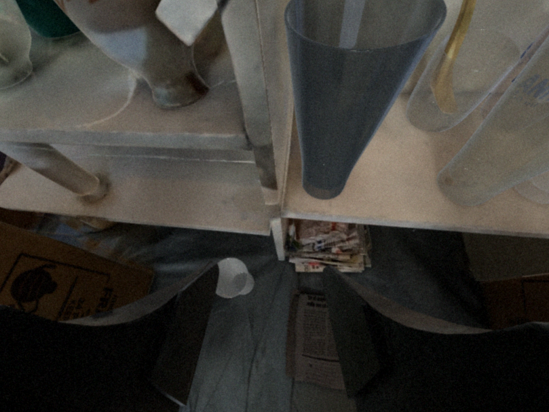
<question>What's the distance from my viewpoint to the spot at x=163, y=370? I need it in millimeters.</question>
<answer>It's 74 mm away.</answer>
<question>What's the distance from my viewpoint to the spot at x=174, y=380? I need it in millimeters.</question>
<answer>It's 84 mm away.</answer>
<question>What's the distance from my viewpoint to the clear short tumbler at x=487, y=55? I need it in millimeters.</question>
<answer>It's 241 mm away.</answer>
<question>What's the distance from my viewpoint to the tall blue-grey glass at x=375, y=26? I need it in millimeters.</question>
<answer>It's 146 mm away.</answer>
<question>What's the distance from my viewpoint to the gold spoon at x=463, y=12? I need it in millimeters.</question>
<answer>It's 188 mm away.</answer>
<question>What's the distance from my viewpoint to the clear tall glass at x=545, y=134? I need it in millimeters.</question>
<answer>It's 145 mm away.</answer>
